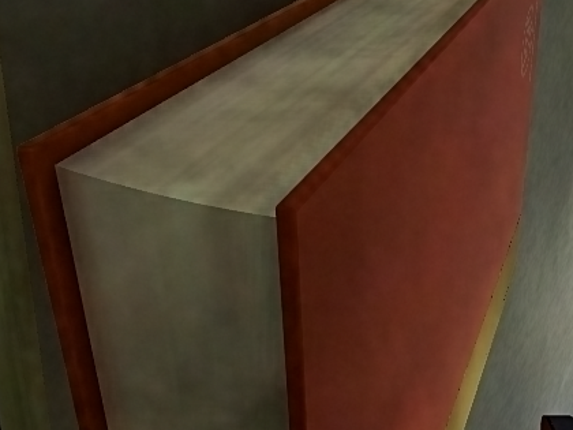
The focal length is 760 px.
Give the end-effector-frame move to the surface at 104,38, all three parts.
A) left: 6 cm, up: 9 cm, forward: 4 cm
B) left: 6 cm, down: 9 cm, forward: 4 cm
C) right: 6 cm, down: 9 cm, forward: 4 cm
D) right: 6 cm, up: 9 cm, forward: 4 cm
A)
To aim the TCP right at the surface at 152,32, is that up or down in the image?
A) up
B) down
A)
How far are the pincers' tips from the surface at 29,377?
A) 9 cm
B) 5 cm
A)
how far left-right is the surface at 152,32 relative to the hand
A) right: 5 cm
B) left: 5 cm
B)
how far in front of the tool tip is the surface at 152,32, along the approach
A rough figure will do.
5 cm
